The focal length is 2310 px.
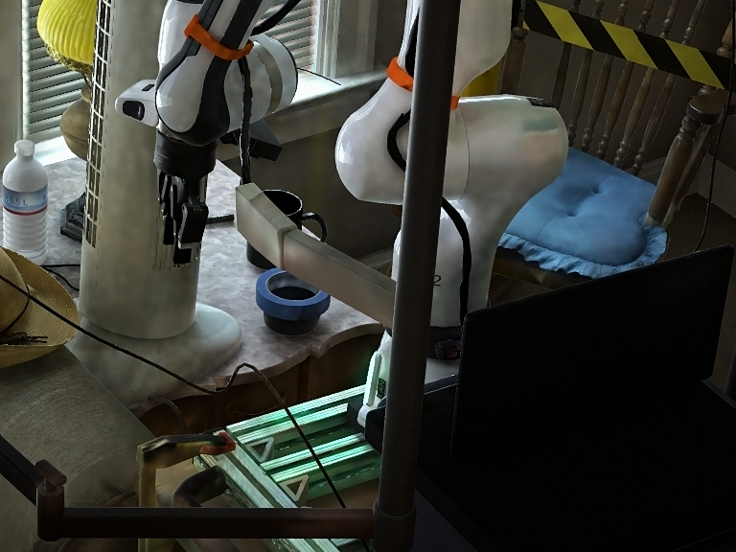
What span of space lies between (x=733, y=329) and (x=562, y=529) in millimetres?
2322

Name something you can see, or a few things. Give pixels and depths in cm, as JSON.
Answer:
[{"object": "striped barrier", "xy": [539, 22], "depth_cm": 329.8}, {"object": "water bottle", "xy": [25, 230], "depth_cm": 336.1}]

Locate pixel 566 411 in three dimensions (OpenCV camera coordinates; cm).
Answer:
(20.0, 13.6, 232.5)

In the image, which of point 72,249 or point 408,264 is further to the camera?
point 72,249

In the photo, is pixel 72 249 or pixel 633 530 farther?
pixel 72 249

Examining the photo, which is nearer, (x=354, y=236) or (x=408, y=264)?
(x=408, y=264)

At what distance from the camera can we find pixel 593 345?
90.43 inches

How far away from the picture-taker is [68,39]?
326.3cm

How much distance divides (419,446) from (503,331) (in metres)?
0.156

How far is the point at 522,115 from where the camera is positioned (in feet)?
8.098

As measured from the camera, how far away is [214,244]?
3.497m

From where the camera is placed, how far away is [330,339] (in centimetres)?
329.8

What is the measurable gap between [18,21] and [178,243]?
3.002 feet

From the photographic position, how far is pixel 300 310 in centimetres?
325.2

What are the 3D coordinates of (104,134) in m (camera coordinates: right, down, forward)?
(-0.340, -0.183, 2.992)

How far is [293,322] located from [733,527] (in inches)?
44.54

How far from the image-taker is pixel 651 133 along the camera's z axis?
406.3 centimetres

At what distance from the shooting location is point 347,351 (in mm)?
3372
